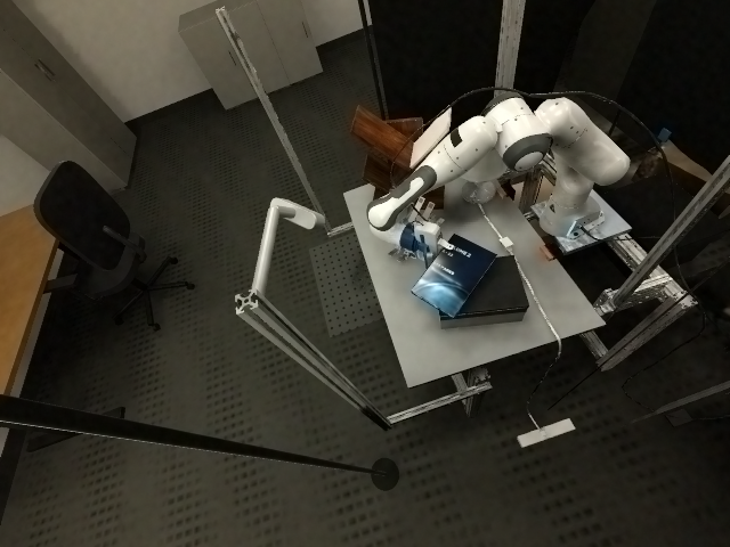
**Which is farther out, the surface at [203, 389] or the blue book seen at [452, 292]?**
The surface at [203, 389]

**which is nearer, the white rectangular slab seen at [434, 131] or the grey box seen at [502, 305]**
The grey box

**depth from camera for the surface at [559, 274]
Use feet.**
3.6 feet

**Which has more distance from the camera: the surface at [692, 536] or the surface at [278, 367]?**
The surface at [278, 367]

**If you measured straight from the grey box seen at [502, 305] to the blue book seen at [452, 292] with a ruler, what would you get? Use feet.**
0.5 feet

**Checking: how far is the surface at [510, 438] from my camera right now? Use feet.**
5.3 feet

